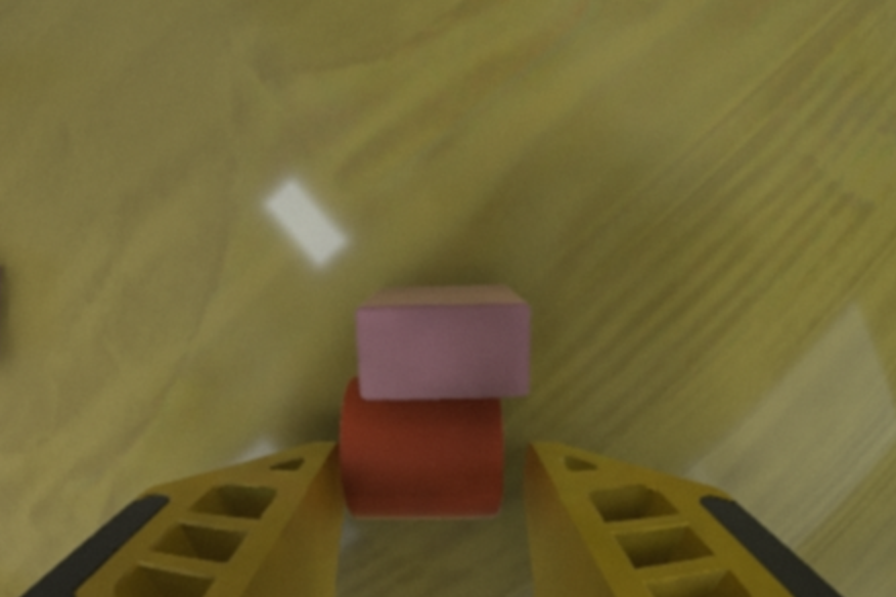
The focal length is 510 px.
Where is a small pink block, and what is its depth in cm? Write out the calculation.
Location: (471, 338)
Edges: (356, 344), (529, 340)
Apparent size = sqrt((529 - 356)**2 + (344 - 340)**2) = 173 px
Actual size ~ 2.8 cm
Depth = focal length * actual size / apparent size = 510 * 2.8 / 173 = 8.3 cm
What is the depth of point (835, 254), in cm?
10.4
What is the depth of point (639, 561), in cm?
6.1
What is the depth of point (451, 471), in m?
0.08
